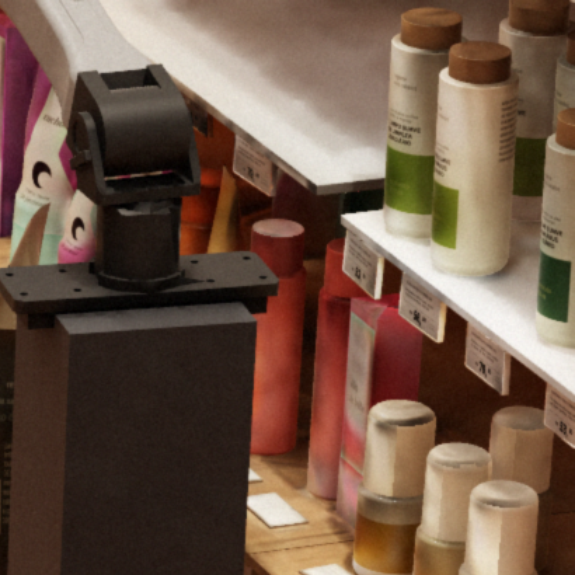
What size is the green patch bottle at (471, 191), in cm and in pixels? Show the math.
Real size ≈ 17.3 cm
Edge pixels: (467, 275), (481, 40)
Size in pixels = √((481 − 467)² + (275 − 40)²) = 235 px
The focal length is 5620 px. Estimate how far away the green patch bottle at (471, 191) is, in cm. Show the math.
Distance = focal length × real size ÷ size in pixels = 5620 × 17.3 ÷ 235 = 413.7 cm
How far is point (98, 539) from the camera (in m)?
4.083
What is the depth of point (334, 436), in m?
4.446
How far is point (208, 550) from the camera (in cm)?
410.8
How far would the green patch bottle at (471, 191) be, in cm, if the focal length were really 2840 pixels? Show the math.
Distance = focal length × real size ÷ size in pixels = 2840 × 17.3 ÷ 235 = 209.1 cm
